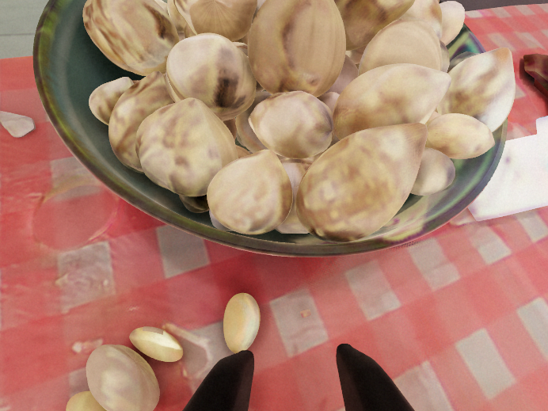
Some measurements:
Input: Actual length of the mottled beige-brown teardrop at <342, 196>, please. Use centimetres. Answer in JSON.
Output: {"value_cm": 5.8}
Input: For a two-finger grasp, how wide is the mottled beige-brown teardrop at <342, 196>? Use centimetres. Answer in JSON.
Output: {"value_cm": 3.5}
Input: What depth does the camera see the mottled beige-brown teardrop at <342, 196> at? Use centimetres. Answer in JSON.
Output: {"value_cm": 9.0}
